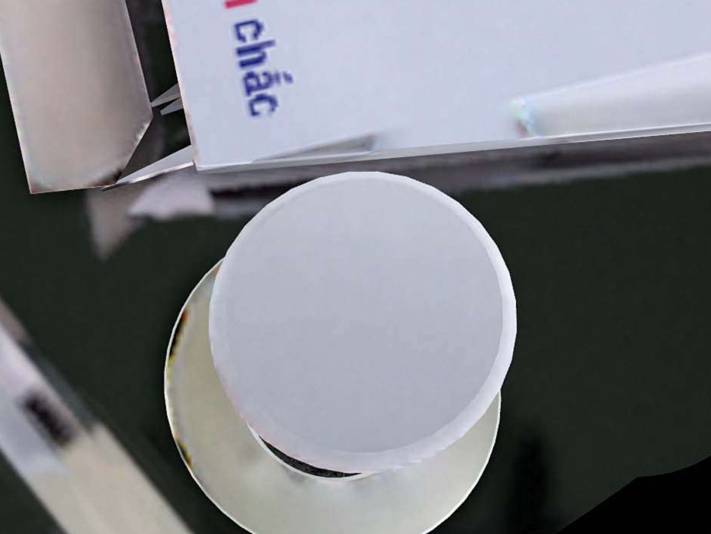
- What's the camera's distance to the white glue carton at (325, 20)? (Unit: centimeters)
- Approx. 15.5 centimeters
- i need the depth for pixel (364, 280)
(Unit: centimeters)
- Approx. 7.0 centimeters
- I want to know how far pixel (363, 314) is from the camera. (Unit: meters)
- Approx. 0.070 meters
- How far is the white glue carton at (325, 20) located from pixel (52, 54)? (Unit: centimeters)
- Approx. 4.1 centimeters
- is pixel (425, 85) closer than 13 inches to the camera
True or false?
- True
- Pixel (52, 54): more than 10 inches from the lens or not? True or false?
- False
